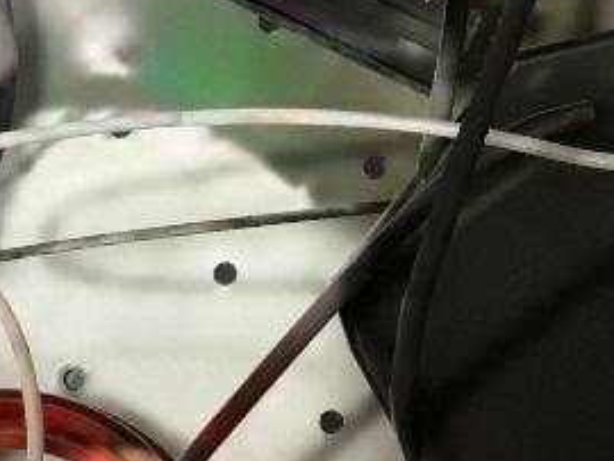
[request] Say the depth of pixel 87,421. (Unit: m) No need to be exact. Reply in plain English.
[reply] It's 1.3 m away.
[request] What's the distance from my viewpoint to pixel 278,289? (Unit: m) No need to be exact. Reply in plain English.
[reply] Close to 1.3 m.
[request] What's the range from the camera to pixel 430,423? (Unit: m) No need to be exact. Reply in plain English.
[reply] I'd estimate 1.2 m.
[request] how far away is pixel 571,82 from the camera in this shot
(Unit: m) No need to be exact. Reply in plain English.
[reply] Approximately 1.3 m.
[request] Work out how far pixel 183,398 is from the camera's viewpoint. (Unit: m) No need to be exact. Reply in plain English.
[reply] I'd say 1.3 m.
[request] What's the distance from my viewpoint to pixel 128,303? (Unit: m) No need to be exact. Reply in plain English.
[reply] 1.3 m.
